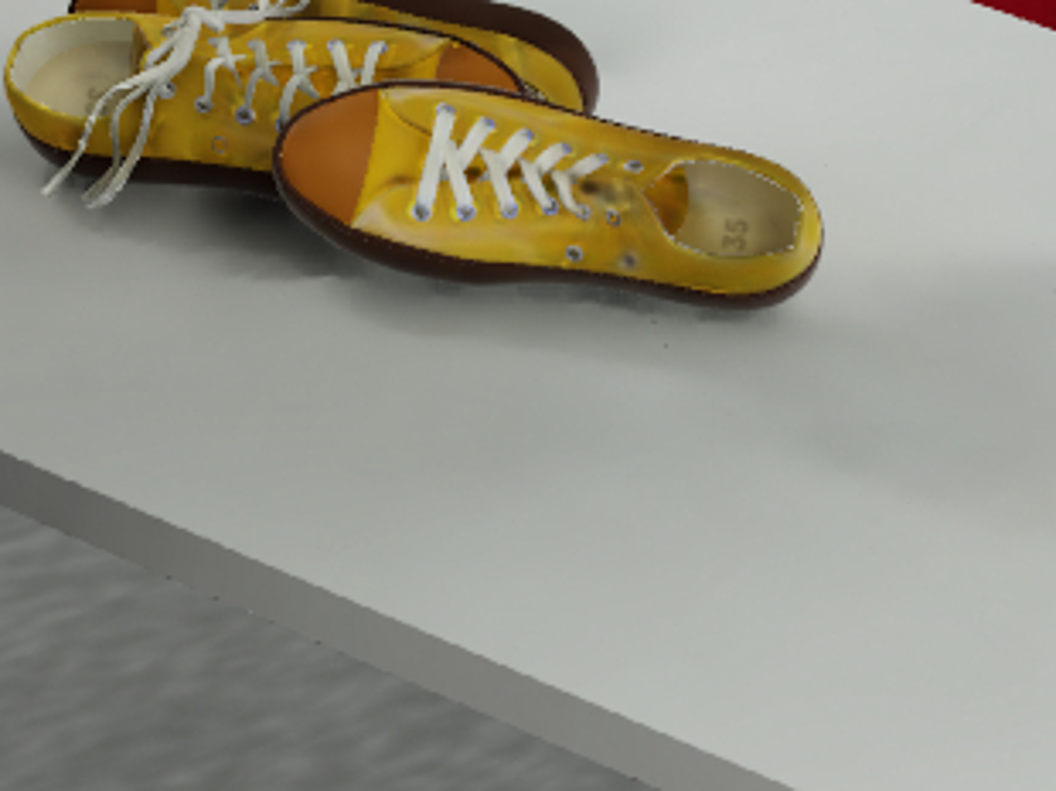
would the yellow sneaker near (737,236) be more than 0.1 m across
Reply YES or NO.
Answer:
NO
